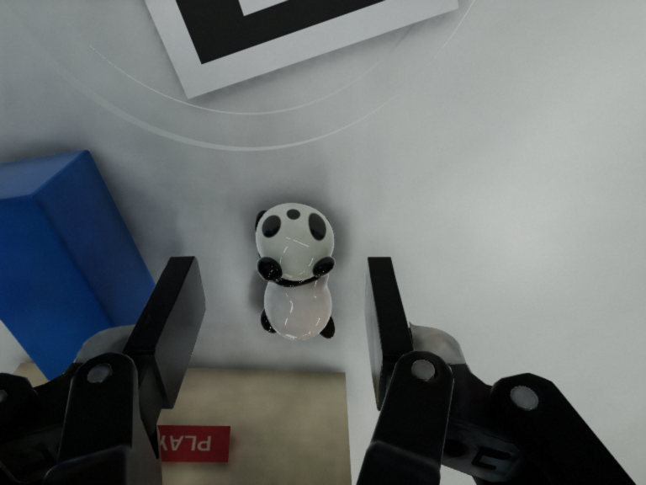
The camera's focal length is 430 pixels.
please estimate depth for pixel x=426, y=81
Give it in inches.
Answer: 4.4
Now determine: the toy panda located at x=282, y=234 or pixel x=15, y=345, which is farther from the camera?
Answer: pixel x=15, y=345
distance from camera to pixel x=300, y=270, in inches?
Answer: 4.7
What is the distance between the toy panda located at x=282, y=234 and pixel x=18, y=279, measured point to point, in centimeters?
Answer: 6.9
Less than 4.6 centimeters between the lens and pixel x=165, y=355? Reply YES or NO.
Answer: NO
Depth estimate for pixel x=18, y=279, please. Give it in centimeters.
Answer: 11.1
